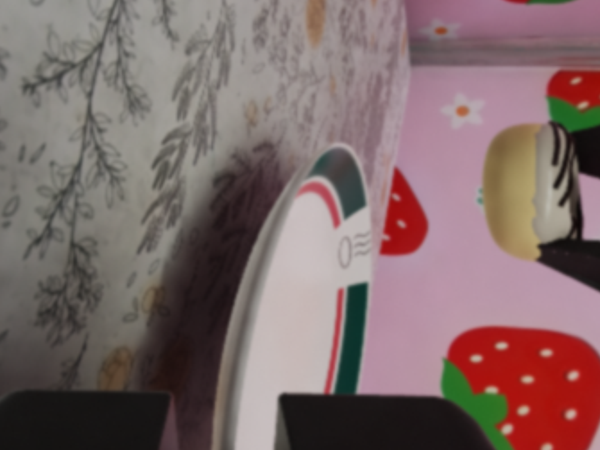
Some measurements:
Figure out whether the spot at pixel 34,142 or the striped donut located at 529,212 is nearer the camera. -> It's the spot at pixel 34,142.
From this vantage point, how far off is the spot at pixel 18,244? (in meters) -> Approximately 0.096 m.
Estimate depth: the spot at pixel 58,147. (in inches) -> That's 3.9 in.
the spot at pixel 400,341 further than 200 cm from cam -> no
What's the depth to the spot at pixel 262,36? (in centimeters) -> Maybe 20.1 cm.
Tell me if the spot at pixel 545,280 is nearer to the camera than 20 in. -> no
